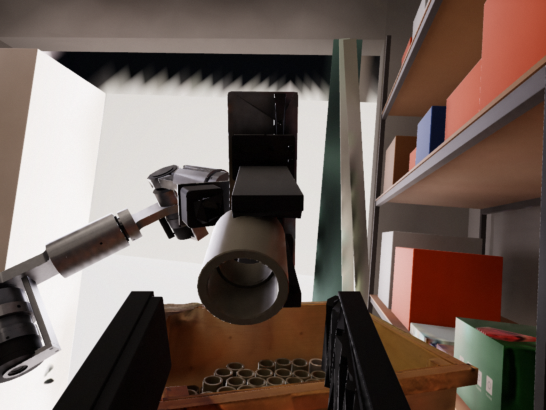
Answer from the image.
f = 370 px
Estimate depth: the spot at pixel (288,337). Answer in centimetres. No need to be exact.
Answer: 71 centimetres
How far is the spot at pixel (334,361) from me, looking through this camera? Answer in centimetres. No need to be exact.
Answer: 10 centimetres
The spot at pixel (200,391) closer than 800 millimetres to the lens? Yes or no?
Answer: Yes
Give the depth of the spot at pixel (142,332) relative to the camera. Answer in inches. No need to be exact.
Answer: 4 inches
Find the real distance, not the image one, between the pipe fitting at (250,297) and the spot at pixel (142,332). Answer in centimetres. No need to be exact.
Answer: 6 centimetres
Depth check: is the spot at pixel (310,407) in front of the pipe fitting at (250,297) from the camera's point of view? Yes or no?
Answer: No
